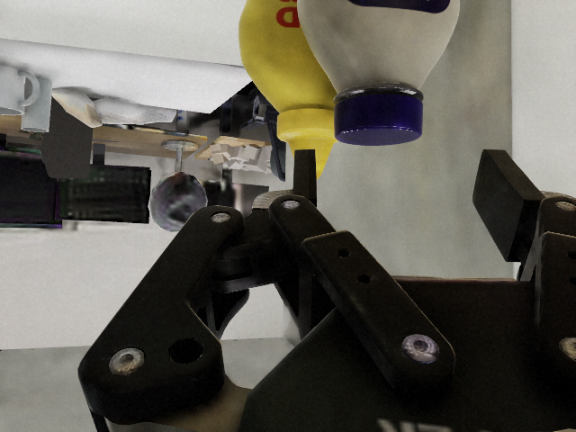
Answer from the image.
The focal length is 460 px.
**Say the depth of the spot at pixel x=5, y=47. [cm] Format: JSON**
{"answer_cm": 72.2}

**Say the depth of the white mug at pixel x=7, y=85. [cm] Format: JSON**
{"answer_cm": 79.7}

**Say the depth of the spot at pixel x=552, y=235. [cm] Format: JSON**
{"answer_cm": 10.0}

